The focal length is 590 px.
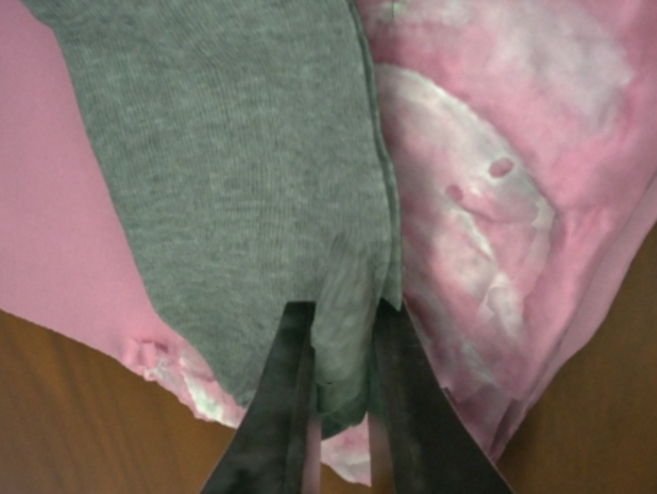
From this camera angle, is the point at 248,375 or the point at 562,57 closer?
the point at 562,57

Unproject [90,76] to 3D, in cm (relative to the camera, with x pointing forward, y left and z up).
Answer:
(12.8, 5.1, 3.7)

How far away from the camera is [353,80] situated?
91 millimetres

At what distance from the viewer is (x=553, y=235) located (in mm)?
104

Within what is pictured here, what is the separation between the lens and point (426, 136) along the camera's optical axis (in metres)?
0.100

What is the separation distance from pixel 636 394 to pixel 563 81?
0.258ft

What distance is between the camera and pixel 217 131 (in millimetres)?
123

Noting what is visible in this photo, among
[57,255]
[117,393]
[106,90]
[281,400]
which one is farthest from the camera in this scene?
[117,393]

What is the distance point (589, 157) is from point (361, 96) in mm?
37

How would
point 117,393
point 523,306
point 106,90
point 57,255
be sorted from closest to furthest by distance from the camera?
point 523,306
point 106,90
point 57,255
point 117,393

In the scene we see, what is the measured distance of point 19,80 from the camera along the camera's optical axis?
0.493ft

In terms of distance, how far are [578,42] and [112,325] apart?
0.152 m

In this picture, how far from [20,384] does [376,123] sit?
23.2 centimetres

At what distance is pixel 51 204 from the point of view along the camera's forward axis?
170mm

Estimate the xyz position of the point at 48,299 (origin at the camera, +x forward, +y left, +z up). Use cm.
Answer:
(19.2, 9.0, -1.7)

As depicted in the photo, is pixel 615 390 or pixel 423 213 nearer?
pixel 423 213

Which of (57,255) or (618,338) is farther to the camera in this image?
(57,255)

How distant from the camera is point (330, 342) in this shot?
0.301 feet

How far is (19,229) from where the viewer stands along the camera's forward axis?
18.2cm

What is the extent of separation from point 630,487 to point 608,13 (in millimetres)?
117

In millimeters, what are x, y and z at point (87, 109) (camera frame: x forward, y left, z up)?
(132, 53, 31)

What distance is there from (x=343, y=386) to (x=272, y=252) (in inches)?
1.47

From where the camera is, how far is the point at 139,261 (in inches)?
5.91
